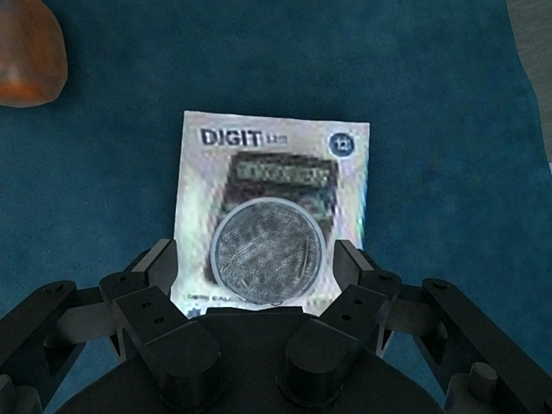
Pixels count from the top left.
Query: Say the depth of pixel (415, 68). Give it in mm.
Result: 214 millimeters
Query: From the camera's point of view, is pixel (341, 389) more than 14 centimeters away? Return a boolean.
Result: False
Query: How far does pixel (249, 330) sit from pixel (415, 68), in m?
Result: 0.230 meters
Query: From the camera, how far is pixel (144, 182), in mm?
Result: 205 millimeters
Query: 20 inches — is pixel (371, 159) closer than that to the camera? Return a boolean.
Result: True
